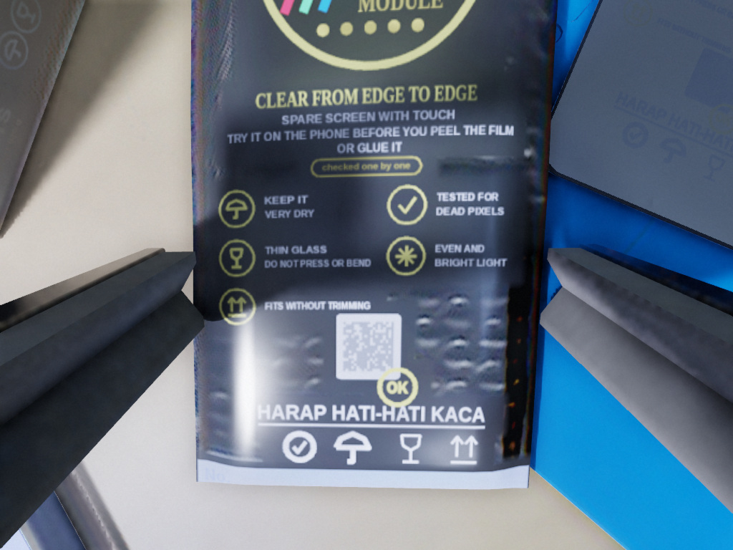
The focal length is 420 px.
Tell me the distance from the viewpoint to the dark grey phone screen at 604,194. In inches, please. Leave out the unit.
4.2

The dark grey phone screen at 604,194 to the spot at pixel 117,492, how far? In inches, please. Leave out the unit.
6.1

What's the depth to the spot at pixel 369,198? In inches, please. Leave out the unit.
3.9

how far away is the spot at pixel 462,332 from the camera in this shot
In inches, please. Leave out the unit.
4.0

Depth of the spot at pixel 490,228 from the viewer? In inches, please. Leave out the unit.
3.9

From where this photo was taken, how far away is the spot at pixel 174,250? In inches, please. Leave out the unit.
4.5

